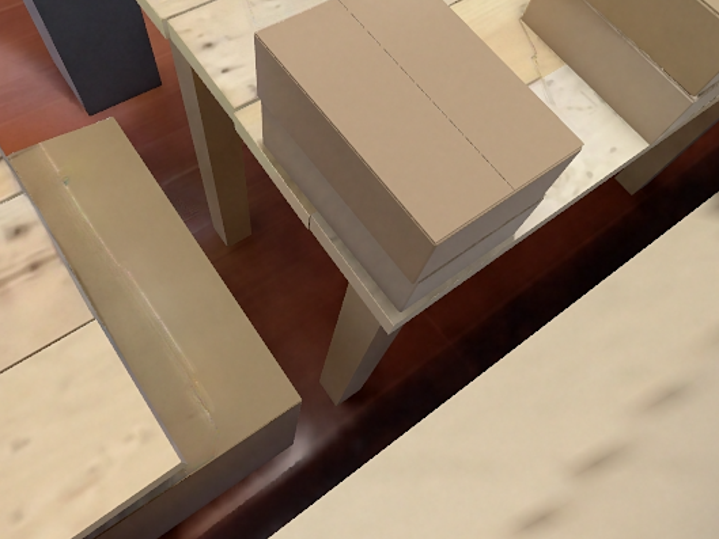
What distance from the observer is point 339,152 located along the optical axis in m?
0.28

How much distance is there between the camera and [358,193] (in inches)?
11.55

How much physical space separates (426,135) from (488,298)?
72.1cm

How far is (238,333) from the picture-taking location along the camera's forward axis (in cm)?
51.7

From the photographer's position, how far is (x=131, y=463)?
0.986 feet

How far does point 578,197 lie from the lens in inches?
16.11

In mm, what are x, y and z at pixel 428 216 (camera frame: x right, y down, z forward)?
(31, -24, 259)

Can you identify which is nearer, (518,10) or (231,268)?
(518,10)

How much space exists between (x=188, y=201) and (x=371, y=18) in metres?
0.73

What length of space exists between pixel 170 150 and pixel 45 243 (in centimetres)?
71.1

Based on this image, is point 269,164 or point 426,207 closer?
point 426,207

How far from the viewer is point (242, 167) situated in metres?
0.77

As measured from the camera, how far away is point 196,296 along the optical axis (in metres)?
0.53

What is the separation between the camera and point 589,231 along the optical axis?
1036mm

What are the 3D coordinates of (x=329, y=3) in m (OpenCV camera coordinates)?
(-0.016, -0.140, 0.300)

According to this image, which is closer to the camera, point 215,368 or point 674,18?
point 674,18

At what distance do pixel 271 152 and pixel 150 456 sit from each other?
0.20m

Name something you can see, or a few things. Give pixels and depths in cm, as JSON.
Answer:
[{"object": "carton", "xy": [335, 86], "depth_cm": 28.0}]
